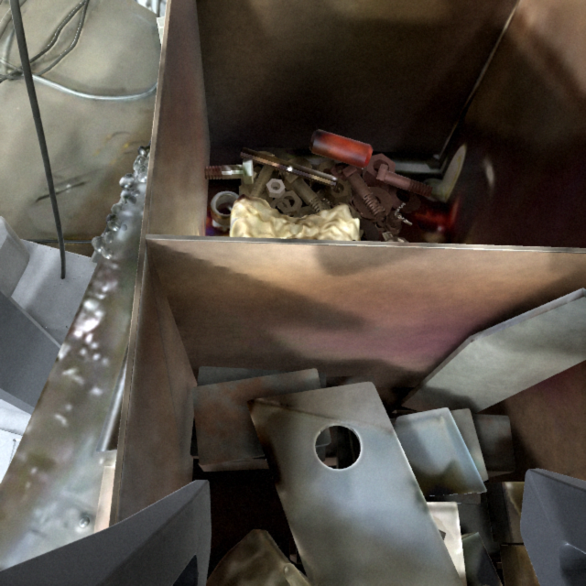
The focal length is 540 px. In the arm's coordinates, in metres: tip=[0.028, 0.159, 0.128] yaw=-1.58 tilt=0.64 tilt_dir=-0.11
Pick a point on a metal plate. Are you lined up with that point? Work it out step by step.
Metal plate: pixel (382, 539)
Where the gripper would land, going straight down: (311, 517)
Error right in the picture: about 0.025 m
Error up in the picture: about -0.008 m
Picture right, in the arm's axes = (cos(yaw), sin(yaw)) = (cos(-1.58), sin(-1.58)) = (-0.009, -1.000)
Picture up, in the arm's axes = (-sin(yaw), cos(yaw)) = (1.000, -0.009)
Move = error right * picture right + error up * picture up = 0.025 * (-0.009, -1.000) + (-0.008) * (1.000, -0.009) = (-0.008, -0.025) m
New position = tip + move = (0.028, 0.159) + (-0.008, -0.025) = (0.020, 0.134) m
Length of the move = sqrt((-0.008)^2 + (-0.025)^2) = 0.026 m
Lined up (within 0.02 m)? 0.026 >= 0.02, so no
